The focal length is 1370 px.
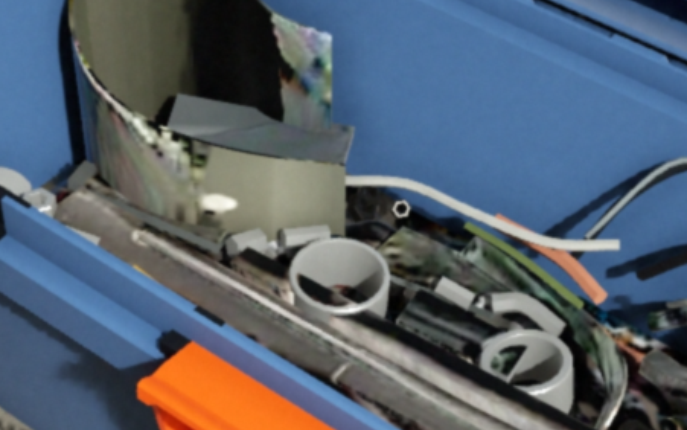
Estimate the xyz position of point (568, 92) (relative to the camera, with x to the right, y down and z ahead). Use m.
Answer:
(0.064, -0.035, 0.391)

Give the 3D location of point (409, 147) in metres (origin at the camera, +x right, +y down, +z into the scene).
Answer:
(0.021, -0.022, 0.442)

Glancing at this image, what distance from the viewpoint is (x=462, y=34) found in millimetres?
403

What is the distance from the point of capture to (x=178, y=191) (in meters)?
0.41

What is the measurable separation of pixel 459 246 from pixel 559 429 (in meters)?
0.10

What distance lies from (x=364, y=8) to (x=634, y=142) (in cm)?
9.3

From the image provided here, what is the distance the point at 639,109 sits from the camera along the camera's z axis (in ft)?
1.24

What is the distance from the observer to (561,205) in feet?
1.36

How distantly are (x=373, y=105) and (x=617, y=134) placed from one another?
8.7 centimetres

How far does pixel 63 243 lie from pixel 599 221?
155 millimetres

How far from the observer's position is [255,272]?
402mm

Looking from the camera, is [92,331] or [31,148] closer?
[92,331]

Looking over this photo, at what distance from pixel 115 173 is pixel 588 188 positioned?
0.471 ft

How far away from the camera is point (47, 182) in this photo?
0.46 metres

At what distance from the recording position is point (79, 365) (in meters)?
0.37

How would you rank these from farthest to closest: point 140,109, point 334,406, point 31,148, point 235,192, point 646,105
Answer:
point 140,109 → point 31,148 → point 235,192 → point 646,105 → point 334,406

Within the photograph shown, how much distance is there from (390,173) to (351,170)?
0.056 feet

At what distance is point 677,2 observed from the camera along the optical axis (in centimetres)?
42.1

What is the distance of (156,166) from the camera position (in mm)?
409

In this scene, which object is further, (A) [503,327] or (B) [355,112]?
(B) [355,112]

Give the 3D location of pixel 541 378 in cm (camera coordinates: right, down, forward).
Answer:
(5.8, 4.8, 39.8)

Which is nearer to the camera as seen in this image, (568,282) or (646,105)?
(646,105)

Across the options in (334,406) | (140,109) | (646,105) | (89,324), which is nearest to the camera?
(334,406)
